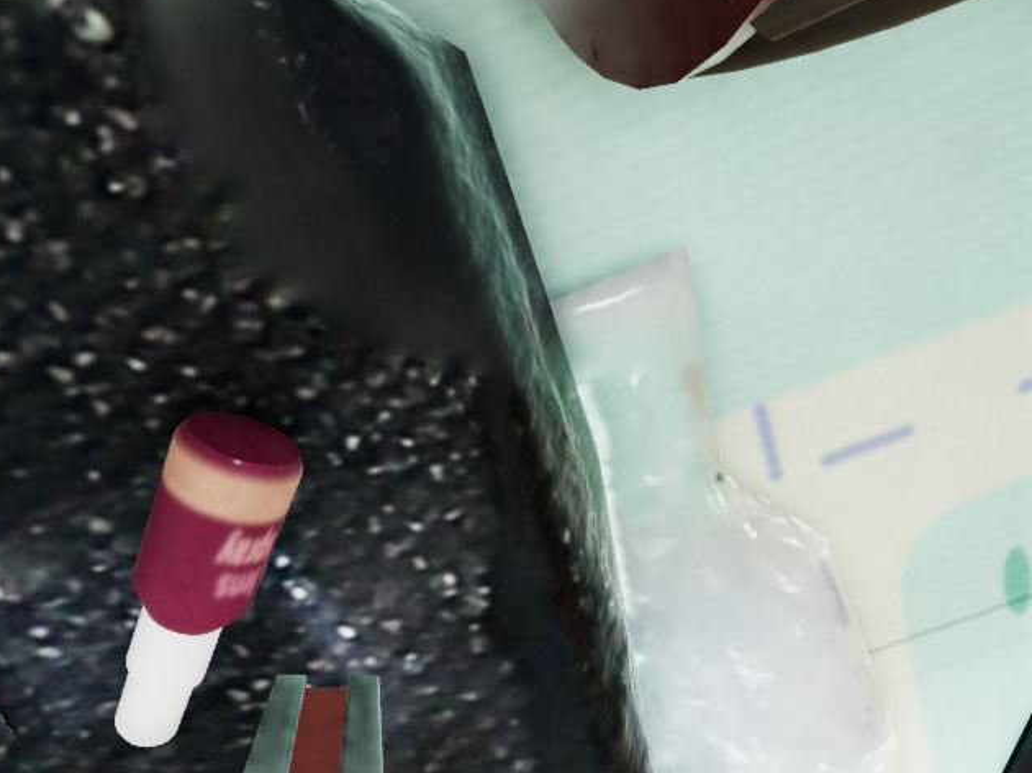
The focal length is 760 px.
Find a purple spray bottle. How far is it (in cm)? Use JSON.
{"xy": [239, 516], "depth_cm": 16.8}
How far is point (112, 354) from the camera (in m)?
0.186
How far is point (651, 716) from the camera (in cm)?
28.5
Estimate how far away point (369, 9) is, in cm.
18.3
